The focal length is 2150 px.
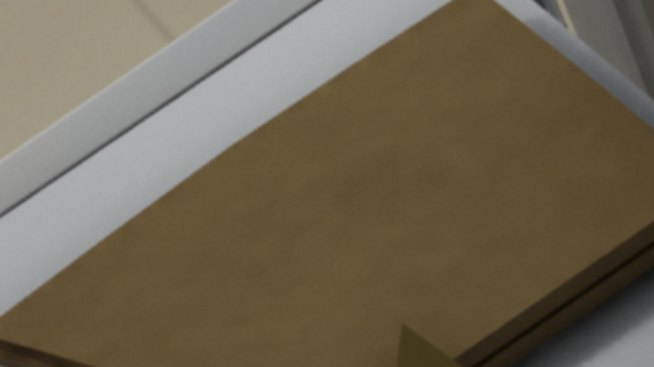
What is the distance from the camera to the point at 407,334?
0.938 ft

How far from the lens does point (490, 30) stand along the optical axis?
1.167 feet

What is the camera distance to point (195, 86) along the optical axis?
39.0cm

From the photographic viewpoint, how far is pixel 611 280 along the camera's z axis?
12.48 inches

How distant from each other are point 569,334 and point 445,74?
0.180 feet

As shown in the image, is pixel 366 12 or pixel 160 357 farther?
pixel 366 12

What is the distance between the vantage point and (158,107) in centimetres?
39.0

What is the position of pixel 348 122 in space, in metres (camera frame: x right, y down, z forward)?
(0.004, -0.010, 0.353)

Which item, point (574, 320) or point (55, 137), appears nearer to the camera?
point (574, 320)

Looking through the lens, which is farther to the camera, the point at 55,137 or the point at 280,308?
the point at 55,137

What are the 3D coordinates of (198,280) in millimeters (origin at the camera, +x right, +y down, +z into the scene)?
(-20, 15, 341)

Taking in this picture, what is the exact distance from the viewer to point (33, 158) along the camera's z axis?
393 mm

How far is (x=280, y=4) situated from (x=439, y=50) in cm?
4.9

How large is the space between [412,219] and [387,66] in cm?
3.6

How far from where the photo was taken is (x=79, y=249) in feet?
1.217

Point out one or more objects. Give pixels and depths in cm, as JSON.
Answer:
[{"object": "small flat carton", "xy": [425, 185], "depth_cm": 33.7}]

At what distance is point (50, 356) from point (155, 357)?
0.066ft

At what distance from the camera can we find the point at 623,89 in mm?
349
